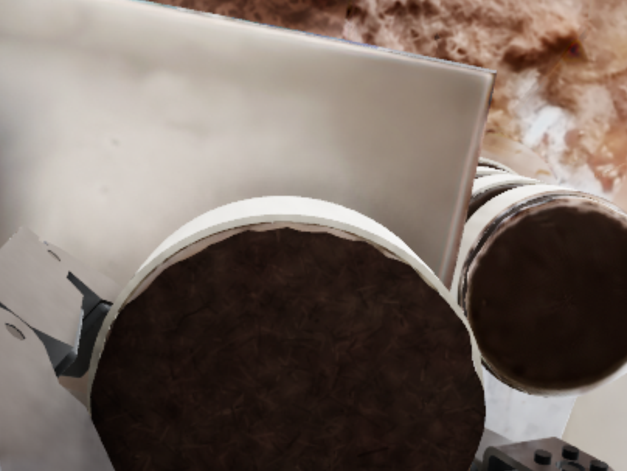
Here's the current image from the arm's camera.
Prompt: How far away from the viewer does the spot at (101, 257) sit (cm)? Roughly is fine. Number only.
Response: 23

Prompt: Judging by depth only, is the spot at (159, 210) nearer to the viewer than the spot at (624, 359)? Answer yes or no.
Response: yes

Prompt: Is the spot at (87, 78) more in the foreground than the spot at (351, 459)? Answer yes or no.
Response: no

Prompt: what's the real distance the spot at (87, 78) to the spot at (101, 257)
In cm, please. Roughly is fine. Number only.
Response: 5

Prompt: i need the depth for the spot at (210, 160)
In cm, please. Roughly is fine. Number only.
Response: 23

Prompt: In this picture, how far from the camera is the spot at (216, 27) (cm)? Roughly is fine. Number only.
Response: 22

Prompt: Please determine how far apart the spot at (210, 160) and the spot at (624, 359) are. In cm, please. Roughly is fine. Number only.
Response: 22

